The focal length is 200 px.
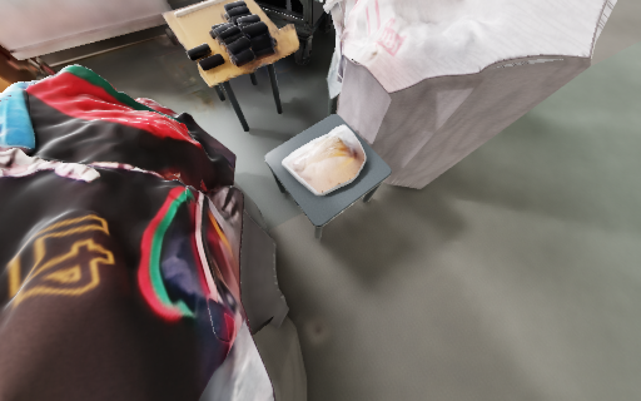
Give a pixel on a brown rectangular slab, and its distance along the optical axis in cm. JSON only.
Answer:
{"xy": [195, 25], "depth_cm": 72.6}

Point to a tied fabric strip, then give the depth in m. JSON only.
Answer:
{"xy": [13, 154], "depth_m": 0.223}

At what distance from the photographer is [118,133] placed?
28.1 centimetres

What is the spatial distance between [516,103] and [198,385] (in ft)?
2.472

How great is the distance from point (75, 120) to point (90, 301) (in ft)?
0.870

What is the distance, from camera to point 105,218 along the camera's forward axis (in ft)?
0.730

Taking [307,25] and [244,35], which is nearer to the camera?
[244,35]

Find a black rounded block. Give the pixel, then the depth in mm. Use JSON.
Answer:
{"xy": [242, 59], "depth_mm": 638}

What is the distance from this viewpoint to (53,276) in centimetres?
18.5

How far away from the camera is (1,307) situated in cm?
17.8

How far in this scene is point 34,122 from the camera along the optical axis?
0.877ft

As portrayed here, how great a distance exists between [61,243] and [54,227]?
0.069ft

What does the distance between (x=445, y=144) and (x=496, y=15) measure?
1.004ft

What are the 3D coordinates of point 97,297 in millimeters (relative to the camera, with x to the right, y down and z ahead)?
(-215, 93, 190)

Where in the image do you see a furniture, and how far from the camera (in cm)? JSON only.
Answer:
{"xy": [235, 104], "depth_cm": 82.1}

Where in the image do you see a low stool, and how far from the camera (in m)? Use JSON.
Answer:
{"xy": [377, 174], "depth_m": 0.600}

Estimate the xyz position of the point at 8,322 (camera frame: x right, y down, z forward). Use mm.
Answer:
(-269, 105, 170)

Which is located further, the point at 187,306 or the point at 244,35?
the point at 244,35

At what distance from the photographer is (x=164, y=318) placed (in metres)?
0.222

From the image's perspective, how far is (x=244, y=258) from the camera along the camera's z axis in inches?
16.40

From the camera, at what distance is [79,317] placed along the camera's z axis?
18.2 centimetres

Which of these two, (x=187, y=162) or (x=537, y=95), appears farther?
(x=537, y=95)
